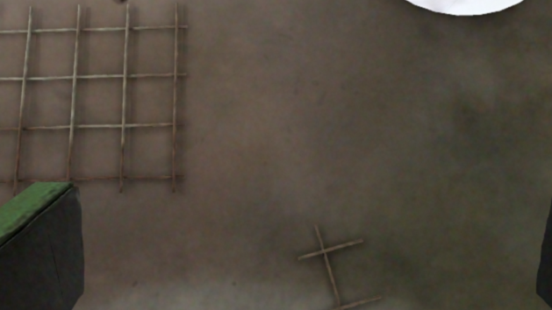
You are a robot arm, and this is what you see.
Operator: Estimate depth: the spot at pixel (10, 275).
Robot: 59 millimetres.
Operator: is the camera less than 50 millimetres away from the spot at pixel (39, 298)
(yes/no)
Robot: No.
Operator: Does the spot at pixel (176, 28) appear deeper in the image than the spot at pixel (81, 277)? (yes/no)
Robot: Yes.
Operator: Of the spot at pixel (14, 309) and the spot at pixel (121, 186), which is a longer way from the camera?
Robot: The spot at pixel (121, 186).
